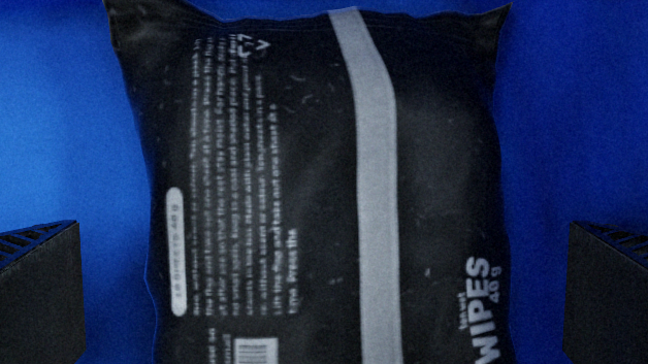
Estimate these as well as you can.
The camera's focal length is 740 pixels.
(1) Guess how far the surface at (155, 176) is from the lens. I need it in cm.
Solution: 14.0
(2) Need depth of the surface at (537, 178) from the camera. I need it in cm.
Solution: 16.4
(3) Estimate, in the real 3D scene, the distance from the surface at (306, 266) to the surface at (100, 153). I need it in cm.
Solution: 5.9
(4) Does the gap between the lens and the surface at (456, 218) exceed 30 cm? Yes or no?
Solution: no
(5) From this vantage point, how far off is the surface at (100, 153)? I need it in cm.
Solution: 16.4
(6) How far apart, point to point, are the surface at (456, 218) and the surface at (537, 178)? I need it in cm.
Solution: 3.1
(7) Work out how far the surface at (10, 4) is from the camera's viewpoint. I need it in cm.
Solution: 15.7
